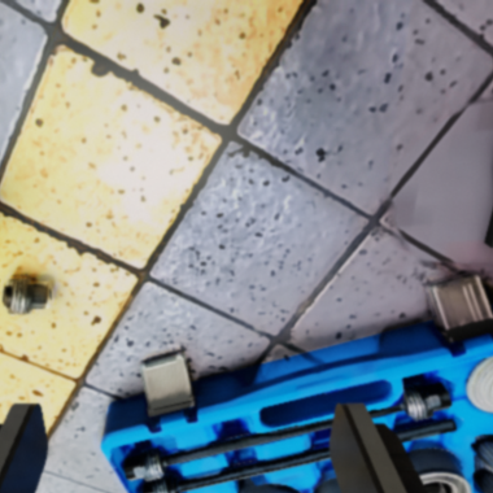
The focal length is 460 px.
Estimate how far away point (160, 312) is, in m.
0.46
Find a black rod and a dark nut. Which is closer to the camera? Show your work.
Black rod: at (166, 489), depth ≈ 49.9 cm
Dark nut: at (40, 293), depth ≈ 41.7 cm
Comparison: 41.7 < 49.9
Closer to the camera: dark nut
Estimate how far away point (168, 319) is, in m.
0.46
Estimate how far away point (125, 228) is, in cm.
41.6
